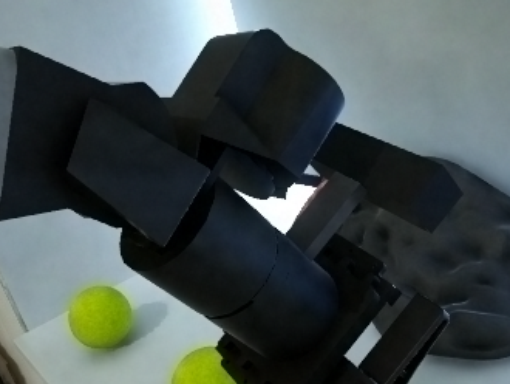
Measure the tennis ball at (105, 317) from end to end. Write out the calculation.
Real size ~ 6.4 cm
Opposite edges: (68, 317), (131, 317)
Apparent size = 131 - 68 = 63 px
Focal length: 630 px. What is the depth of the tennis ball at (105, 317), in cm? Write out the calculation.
Depth = focal length * real size / apparent size = 630 * 6.4 / 63 = 64.0 cm
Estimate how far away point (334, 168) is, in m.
0.34
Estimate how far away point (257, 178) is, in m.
0.28
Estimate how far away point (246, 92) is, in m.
0.28
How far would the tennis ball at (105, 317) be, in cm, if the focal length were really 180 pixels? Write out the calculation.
Depth = focal length * real size / apparent size = 180 * 6.4 / 63 = 18.3 cm
